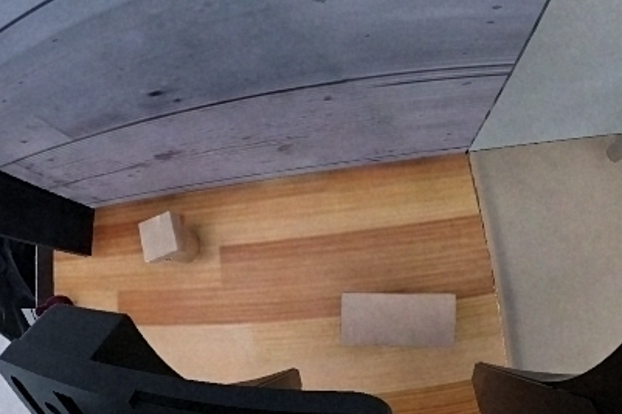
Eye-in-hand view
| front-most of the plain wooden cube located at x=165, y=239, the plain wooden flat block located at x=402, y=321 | The plain wooden flat block. |
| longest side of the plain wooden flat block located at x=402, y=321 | 2 in. |
